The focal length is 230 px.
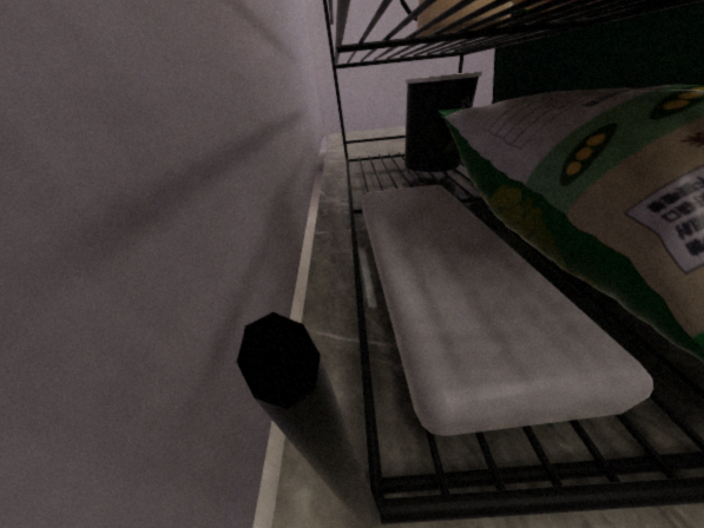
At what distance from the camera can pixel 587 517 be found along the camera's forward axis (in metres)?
0.08

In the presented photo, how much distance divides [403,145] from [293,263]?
43.9cm

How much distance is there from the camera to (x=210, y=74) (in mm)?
97

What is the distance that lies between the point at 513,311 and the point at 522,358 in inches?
0.82

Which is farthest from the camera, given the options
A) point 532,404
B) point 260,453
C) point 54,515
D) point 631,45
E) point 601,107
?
point 631,45

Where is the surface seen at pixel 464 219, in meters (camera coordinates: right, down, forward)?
(0.074, -0.029, 0.152)

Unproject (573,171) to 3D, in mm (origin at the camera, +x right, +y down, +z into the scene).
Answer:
(119, -50, 123)

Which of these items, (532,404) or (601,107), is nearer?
(532,404)

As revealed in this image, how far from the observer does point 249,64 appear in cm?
14.6

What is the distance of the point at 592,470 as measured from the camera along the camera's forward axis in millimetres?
76

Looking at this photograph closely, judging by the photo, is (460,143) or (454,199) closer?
(454,199)

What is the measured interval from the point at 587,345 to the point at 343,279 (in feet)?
0.44

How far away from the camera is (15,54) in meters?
0.04

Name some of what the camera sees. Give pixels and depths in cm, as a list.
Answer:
- flat pale block (471,341): 8.4 cm

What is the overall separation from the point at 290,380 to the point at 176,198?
0.07 meters

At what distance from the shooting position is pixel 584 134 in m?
0.12

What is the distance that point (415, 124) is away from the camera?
28.2cm

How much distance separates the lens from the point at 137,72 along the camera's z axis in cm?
6.1
